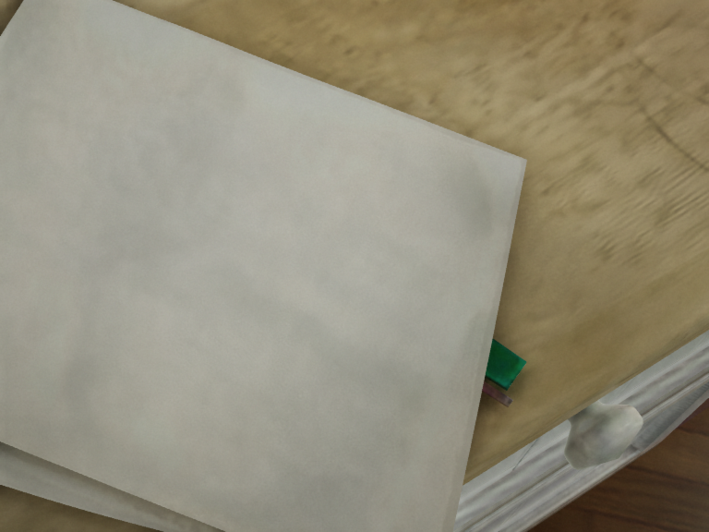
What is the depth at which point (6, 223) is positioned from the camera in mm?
364

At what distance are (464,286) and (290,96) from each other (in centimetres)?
8.3

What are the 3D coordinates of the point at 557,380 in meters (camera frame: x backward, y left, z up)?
(-0.370, -0.060, -0.034)

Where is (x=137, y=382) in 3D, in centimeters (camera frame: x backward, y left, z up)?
(-34.7, 6.0, -3.2)

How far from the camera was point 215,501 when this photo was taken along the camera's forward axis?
33.3 centimetres

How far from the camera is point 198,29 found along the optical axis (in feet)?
1.335

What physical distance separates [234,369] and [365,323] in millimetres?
41

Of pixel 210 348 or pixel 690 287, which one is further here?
pixel 690 287

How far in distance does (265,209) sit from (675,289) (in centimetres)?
13.0

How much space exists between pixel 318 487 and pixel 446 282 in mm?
75

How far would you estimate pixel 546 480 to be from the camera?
2.107ft

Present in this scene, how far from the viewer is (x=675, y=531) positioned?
4.309ft

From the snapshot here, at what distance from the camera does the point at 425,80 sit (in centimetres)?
40.9

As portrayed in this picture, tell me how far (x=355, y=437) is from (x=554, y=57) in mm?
154

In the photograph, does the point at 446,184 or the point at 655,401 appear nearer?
the point at 446,184

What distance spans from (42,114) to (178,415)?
10.6 centimetres

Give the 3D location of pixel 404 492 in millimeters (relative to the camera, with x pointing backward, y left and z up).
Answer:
(-341, -14, -62)

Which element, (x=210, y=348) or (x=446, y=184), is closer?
(x=210, y=348)

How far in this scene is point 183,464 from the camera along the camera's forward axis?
33.7cm

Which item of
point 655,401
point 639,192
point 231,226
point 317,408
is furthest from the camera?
point 655,401

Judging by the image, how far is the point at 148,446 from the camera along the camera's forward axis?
33.8cm

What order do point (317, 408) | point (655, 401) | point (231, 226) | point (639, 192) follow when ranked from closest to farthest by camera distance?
point (317, 408), point (231, 226), point (639, 192), point (655, 401)

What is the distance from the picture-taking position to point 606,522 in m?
1.308
